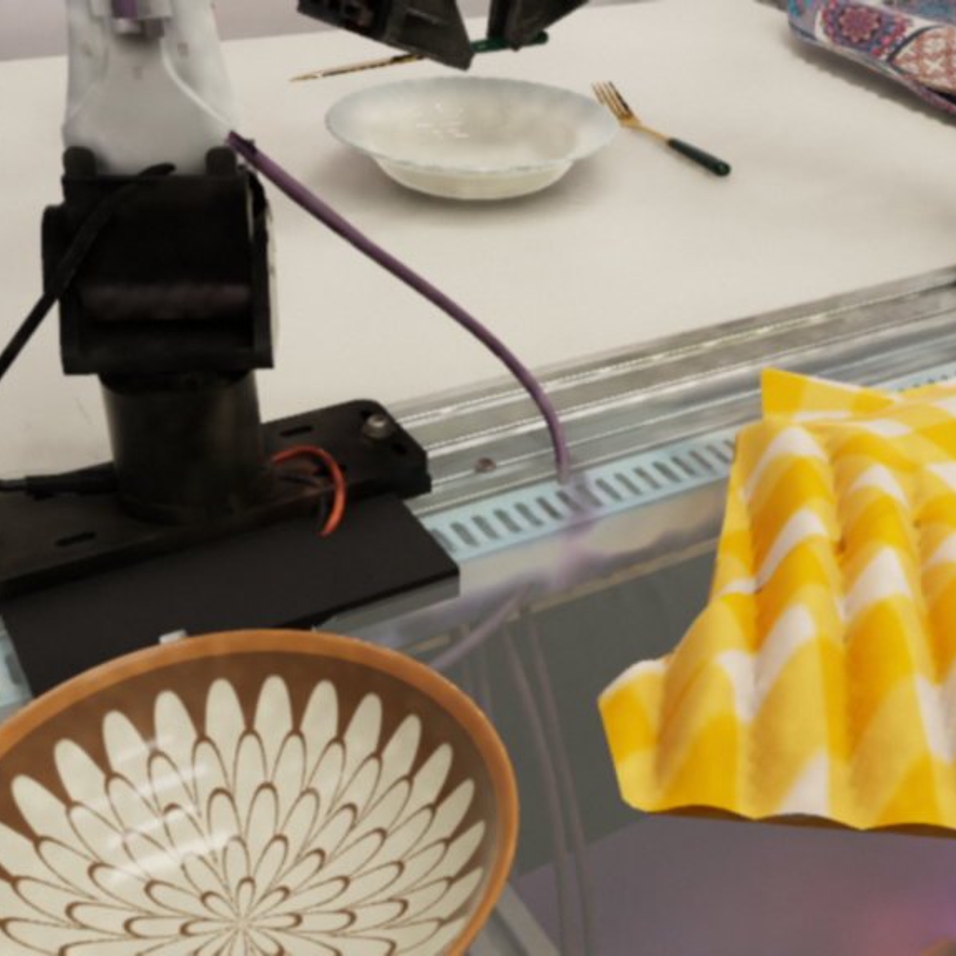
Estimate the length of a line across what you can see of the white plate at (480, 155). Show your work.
Actual size ≈ 19.8 cm
Edges: (333, 137), (617, 137)
Size in pixels = 617 - 333 = 284 px
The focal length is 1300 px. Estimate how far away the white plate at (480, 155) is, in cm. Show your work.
Distance = focal length * actual size / size in pixels = 1300 * 19.8 / 284 = 90.6 cm
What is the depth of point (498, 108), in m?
1.011
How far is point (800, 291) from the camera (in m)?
0.817
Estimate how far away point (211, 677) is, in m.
0.423
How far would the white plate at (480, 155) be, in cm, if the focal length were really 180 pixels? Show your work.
Distance = focal length * actual size / size in pixels = 180 * 19.8 / 284 = 12.5 cm
